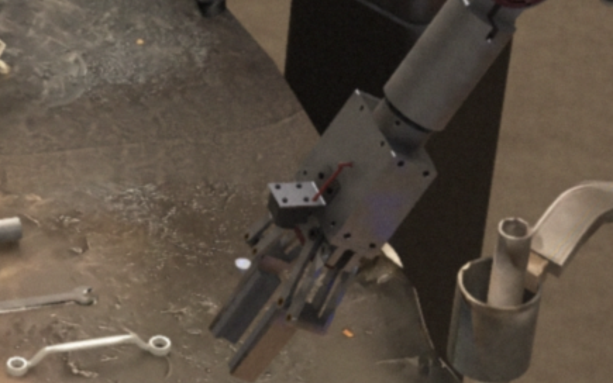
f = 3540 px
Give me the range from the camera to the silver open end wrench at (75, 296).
2.73 metres
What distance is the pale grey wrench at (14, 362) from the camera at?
2.66 metres
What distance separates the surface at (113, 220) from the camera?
2.81 metres
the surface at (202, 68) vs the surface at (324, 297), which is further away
the surface at (202, 68)
